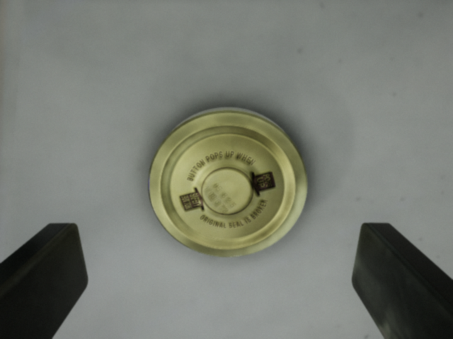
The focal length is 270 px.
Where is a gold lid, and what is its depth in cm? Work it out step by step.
Location: (238, 175)
Opposite edges: (173, 129), (281, 237)
Size in pixels = √((281 - 173)² + (237 - 129)²) = 153 px
True size ≈ 6.5 cm
Distance = focal length × true size / size in pixels = 270 × 6.5 / 153 = 11.5 cm
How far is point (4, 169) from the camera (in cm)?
11.9
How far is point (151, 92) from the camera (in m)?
0.108
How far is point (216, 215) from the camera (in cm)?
11.4
